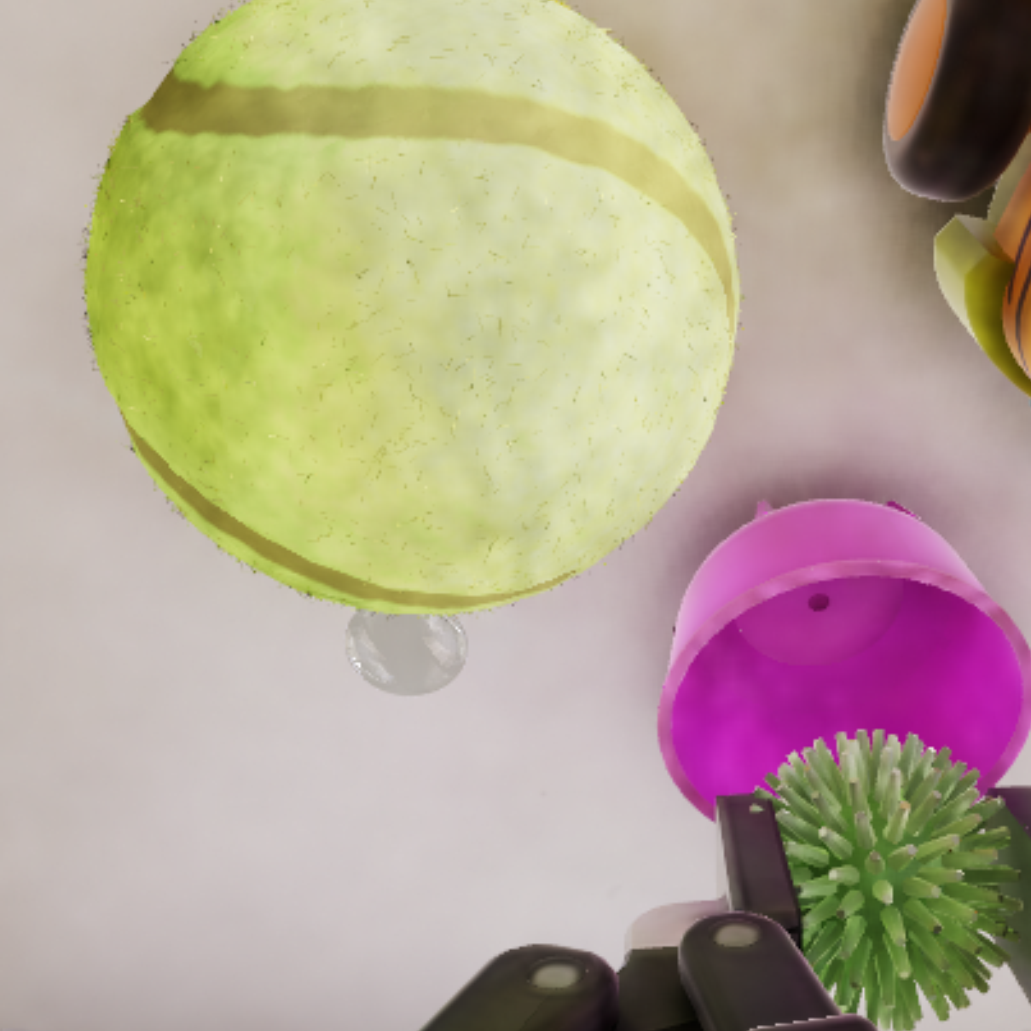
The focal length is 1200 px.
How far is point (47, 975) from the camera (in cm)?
26.4
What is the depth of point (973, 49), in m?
0.134
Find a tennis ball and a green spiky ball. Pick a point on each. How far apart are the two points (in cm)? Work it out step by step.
Tennis ball: pixel (382, 221), depth ~ 9.3 cm
Green spiky ball: pixel (863, 832), depth ~ 14.8 cm
Gap across the image ~ 7.4 cm
Depth gap = 14.8 - 9.3 = 5.5 cm
Straight-line distance = sqrt(gap across the image**2 + depth gap**2) = sqrt(7.4**2 + 5.5**2) = 9.2 cm
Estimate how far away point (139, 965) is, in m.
0.263
